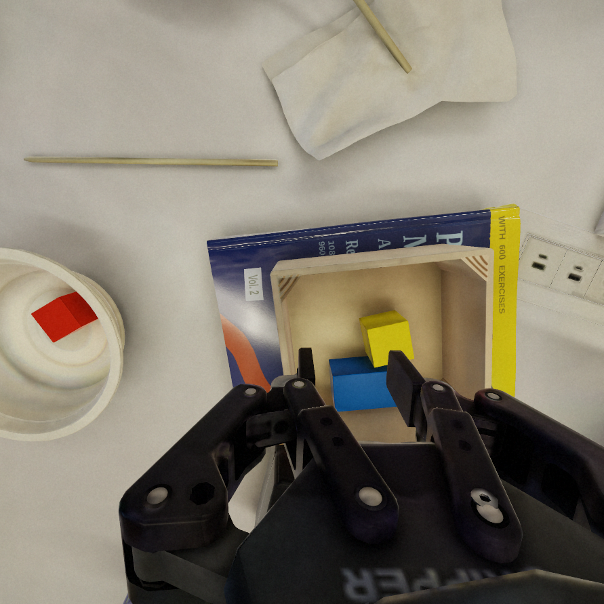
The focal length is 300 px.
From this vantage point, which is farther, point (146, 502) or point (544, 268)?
point (544, 268)

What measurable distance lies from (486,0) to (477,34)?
0.075ft

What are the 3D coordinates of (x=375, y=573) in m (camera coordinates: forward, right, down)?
(0.059, 0.014, 0.051)

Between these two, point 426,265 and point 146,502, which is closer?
point 146,502

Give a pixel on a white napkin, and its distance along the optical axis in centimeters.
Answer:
[345,81], 23.4 centimeters

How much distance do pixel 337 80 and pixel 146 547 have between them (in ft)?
0.96

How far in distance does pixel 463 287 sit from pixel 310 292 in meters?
0.11

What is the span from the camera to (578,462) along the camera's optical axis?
0.288 ft

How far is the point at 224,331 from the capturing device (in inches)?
9.79

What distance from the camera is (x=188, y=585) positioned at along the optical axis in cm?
6.8

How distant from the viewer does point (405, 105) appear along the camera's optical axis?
0.23 m

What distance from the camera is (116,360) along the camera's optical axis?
0.772 feet

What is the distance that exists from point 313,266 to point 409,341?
94 millimetres

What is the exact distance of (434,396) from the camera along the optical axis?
0.379 feet

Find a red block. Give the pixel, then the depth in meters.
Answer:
(66, 319), 0.250 meters

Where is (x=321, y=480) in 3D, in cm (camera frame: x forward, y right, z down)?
(8.0, 0.5, 4.5)

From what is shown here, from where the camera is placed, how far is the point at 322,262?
19.6 cm

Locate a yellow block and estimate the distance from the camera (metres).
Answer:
(377, 331), 0.216 metres

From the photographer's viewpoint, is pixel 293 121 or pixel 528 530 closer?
pixel 528 530

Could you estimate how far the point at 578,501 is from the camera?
8.5 cm

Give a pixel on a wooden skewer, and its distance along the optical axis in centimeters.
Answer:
(235,163), 25.3 centimeters
